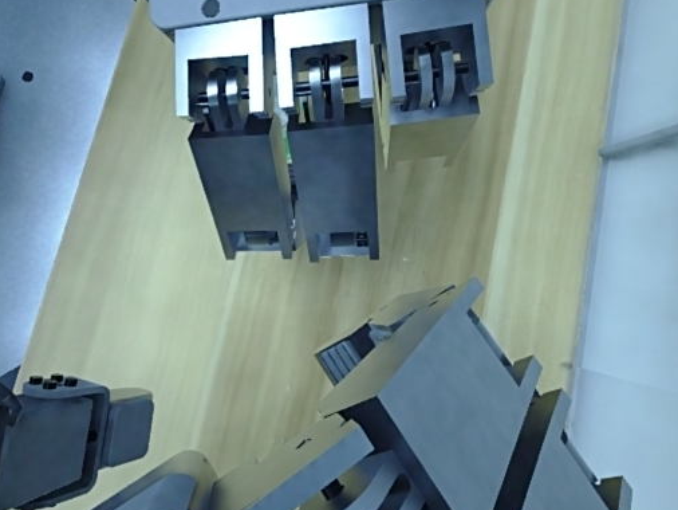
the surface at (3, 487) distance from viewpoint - 120 mm
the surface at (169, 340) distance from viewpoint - 262 mm
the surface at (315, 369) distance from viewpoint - 276 mm
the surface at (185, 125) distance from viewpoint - 269 mm
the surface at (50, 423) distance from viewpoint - 132 mm
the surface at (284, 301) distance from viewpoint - 275 mm
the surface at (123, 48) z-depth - 265 mm
